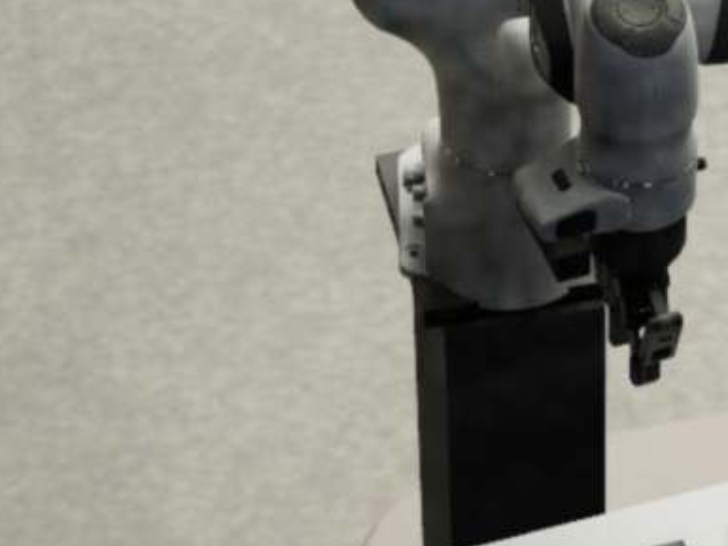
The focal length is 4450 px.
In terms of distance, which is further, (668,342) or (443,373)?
(443,373)

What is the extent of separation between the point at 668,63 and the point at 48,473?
1.86m

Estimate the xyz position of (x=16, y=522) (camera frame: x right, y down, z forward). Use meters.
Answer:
(-0.375, 0.269, 4.811)

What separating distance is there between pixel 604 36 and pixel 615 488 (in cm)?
134.1

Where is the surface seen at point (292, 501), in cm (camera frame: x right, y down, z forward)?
(-7.8, 24.7, 481.9)

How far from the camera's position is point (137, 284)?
5.08 m

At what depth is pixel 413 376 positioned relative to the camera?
4.95 meters

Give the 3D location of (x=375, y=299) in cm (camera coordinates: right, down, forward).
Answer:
(1.3, 3.0, 504.3)

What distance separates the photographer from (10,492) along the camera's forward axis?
15.893 ft

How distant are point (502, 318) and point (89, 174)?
151.9 cm

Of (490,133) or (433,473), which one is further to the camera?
(433,473)

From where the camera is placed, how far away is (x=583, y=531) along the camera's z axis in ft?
11.72

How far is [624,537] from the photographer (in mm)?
3567

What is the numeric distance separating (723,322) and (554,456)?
44.95 inches

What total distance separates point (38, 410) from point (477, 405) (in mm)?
1202

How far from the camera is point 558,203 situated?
320.9 cm

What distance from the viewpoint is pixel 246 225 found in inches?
202.36

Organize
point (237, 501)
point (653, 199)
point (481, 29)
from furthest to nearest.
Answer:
point (237, 501)
point (481, 29)
point (653, 199)

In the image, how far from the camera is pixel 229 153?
523.1 cm

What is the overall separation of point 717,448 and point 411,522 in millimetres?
320

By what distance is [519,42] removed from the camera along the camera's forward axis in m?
3.62

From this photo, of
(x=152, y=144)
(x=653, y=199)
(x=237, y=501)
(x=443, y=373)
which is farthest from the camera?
(x=152, y=144)

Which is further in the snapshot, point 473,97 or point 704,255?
point 704,255
